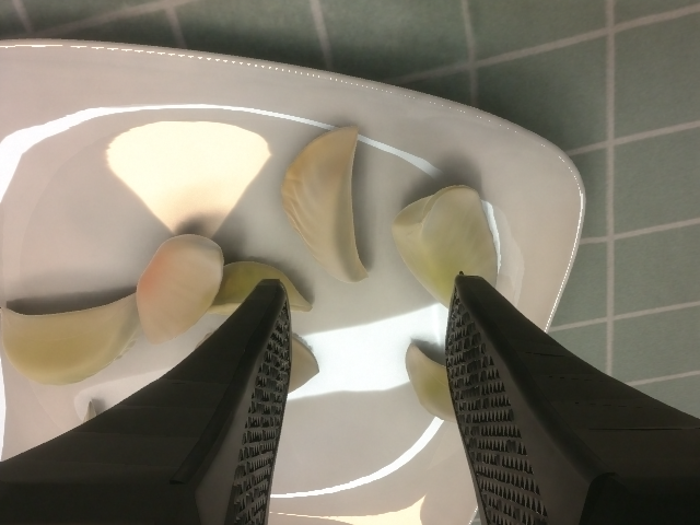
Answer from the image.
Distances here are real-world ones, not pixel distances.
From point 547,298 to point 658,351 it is 7.7 cm.
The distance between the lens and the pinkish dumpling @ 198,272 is 19.9 cm.
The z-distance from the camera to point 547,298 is 21.4 cm.
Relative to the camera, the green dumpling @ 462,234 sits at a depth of 19.6 cm.
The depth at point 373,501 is 28.4 cm.
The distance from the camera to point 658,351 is 25.0 cm.
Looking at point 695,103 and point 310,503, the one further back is point 310,503.
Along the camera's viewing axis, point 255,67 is 17.4 cm out.
